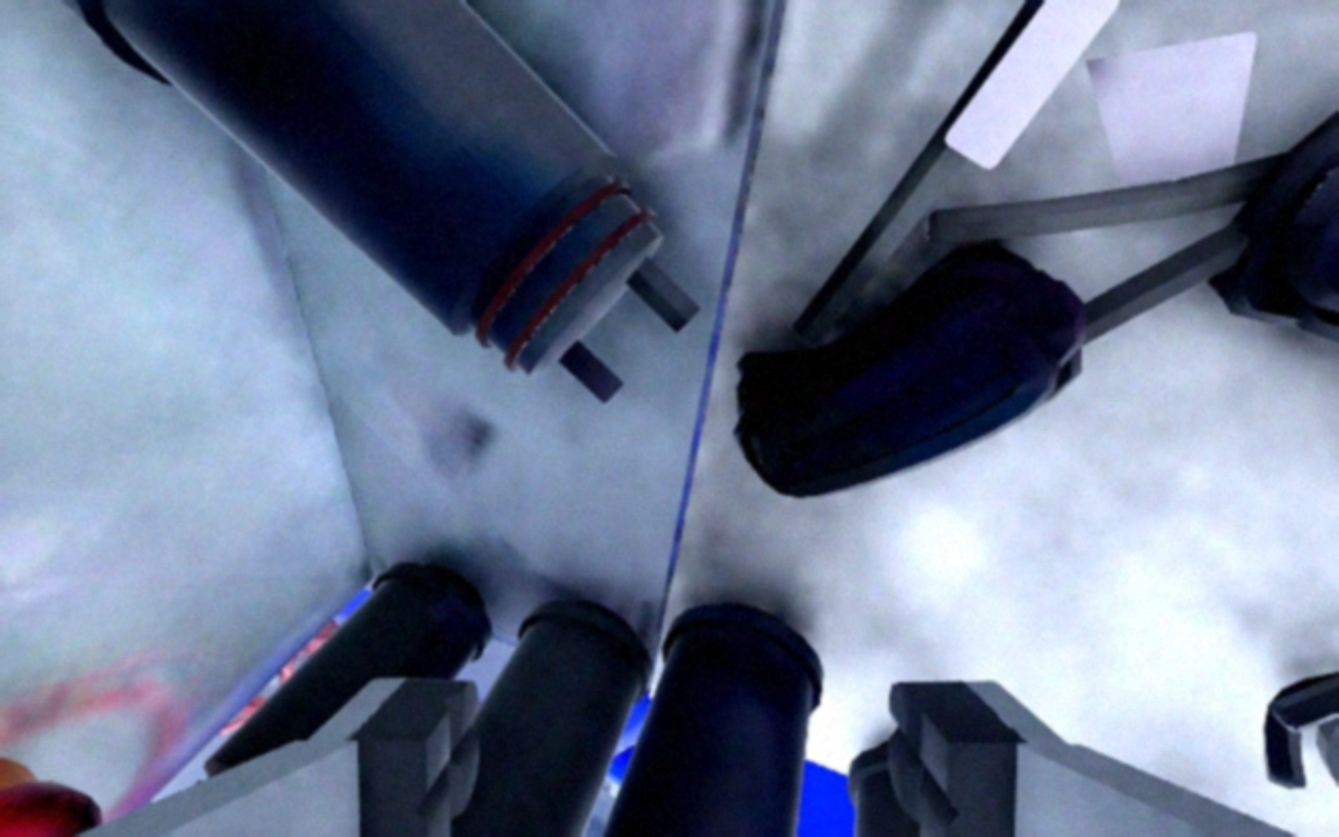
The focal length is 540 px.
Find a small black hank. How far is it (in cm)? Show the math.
Pixel: (925, 377)
Endpoints: (880, 312), (951, 455)
Size in pixels = √((951 − 880)² + (455 − 312)²) = 160 px
Physical size ≈ 2.4 cm
Distance = focal length × physical size ÷ size in pixels = 540 × 2.4 ÷ 160 = 8.1 cm
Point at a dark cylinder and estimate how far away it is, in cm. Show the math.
Pixel: (507, 168)
Endpoints: (325, 221), (488, 25)
Size in pixels = √((488 − 325)² + (221 − 25)²) = 255 px
Physical size ≈ 3.8 cm
Distance = focal length × physical size ÷ size in pixels = 540 × 3.8 ÷ 255 = 8.0 cm
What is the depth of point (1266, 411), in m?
0.091
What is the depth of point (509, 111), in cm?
7.5
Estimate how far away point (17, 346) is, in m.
0.095
